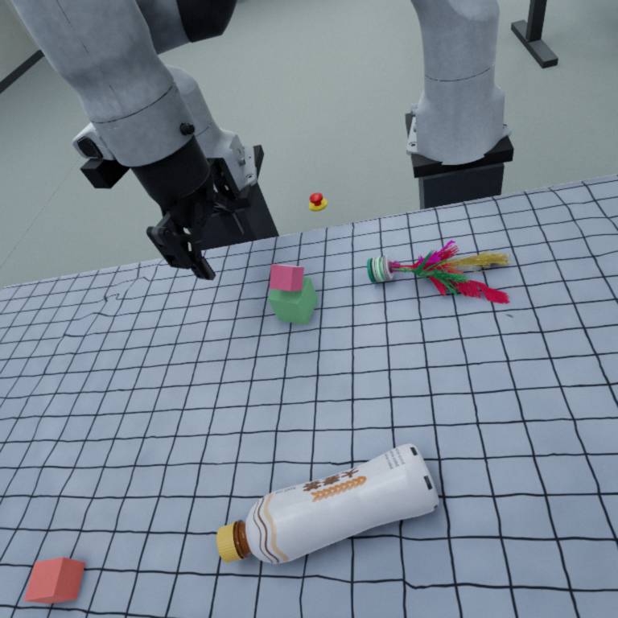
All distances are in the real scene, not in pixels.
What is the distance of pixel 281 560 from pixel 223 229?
0.667 meters

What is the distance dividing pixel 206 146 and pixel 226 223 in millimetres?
307

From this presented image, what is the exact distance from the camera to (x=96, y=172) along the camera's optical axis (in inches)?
16.81

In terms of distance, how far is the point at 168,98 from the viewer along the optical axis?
0.373 metres

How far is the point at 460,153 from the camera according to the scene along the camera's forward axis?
2.369 feet

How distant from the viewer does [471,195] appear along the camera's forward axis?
781mm

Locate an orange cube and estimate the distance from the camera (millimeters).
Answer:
(64, 581), 442 millimeters

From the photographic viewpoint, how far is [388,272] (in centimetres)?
59.6

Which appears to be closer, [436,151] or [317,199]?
[436,151]

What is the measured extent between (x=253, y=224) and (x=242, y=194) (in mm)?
75

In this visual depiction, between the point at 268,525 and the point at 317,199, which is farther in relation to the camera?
the point at 317,199

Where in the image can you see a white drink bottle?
[329, 513]

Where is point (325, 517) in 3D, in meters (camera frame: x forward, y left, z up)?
(0.385, -0.015, -0.196)

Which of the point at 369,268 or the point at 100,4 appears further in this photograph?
the point at 369,268

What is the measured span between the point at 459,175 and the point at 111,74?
0.603 meters

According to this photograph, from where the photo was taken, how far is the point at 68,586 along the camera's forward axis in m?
0.445

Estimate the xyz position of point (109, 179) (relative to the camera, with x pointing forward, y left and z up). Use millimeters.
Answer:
(438, 214, 139)

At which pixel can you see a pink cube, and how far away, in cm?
[294,273], 55.8 cm

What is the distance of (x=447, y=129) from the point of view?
70.3 centimetres

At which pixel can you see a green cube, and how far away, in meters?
[294,306], 0.582 meters

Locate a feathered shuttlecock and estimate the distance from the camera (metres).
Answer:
(439, 274), 0.553 metres

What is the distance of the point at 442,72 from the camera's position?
2.108 feet
